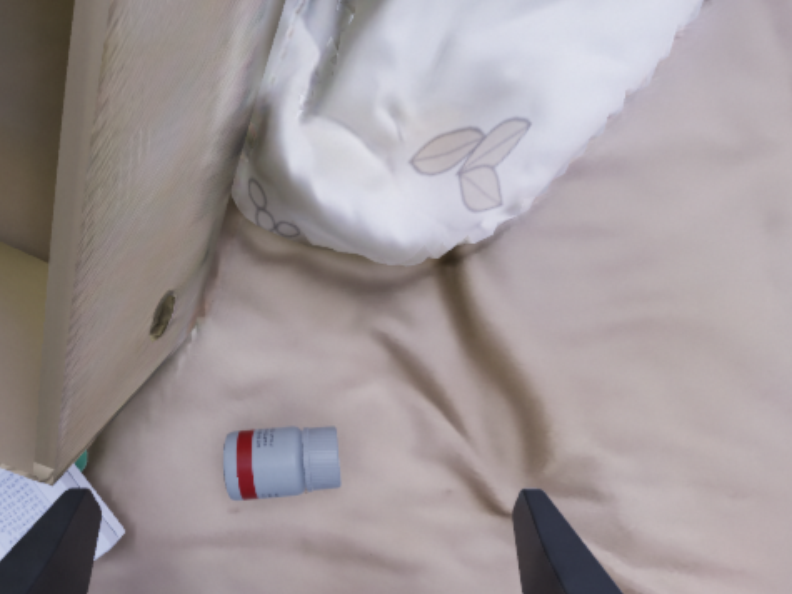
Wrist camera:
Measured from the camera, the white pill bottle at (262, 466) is 8.9 inches away.
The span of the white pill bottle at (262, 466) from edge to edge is 1.3 inches.
